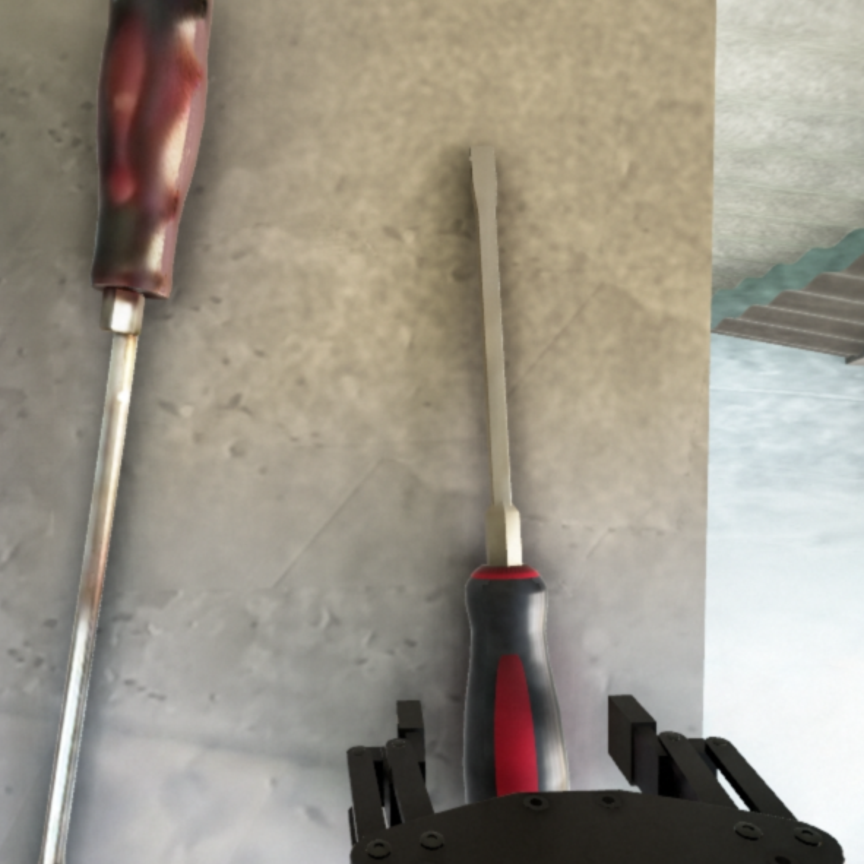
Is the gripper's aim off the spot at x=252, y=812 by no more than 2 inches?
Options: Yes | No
No

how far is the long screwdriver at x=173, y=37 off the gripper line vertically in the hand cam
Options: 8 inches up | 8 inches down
8 inches up

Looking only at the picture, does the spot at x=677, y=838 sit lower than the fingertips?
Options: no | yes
yes

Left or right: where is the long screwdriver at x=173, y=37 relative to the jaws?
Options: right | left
left

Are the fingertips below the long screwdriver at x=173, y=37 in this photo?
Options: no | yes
yes

